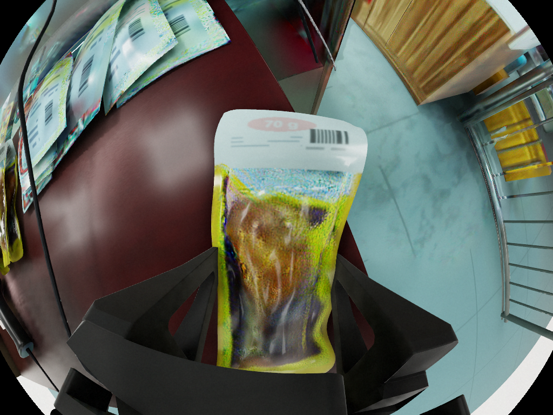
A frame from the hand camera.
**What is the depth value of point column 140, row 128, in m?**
0.125 m

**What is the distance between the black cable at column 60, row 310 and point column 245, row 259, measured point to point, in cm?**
14.9 cm

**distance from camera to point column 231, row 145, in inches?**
4.5 in

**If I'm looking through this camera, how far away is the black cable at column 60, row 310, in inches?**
3.3 in

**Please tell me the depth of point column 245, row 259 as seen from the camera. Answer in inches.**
3.9 in

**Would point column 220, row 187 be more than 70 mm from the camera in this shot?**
yes

